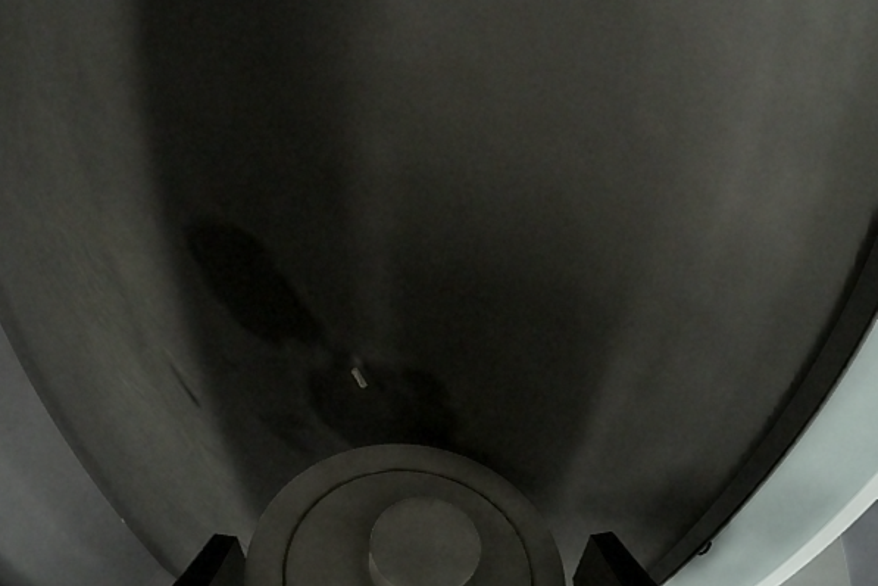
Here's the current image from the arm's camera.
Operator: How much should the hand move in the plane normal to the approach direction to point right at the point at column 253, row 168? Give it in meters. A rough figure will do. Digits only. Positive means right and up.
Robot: (-0.04, +0.09)
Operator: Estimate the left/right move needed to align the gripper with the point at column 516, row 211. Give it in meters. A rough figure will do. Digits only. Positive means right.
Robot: +0.02
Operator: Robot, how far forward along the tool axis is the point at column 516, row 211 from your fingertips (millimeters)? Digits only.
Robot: 18
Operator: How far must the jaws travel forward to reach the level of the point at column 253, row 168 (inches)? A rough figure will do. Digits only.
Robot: 2
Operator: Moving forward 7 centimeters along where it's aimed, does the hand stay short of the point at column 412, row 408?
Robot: no
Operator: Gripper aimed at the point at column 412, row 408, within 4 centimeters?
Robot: yes
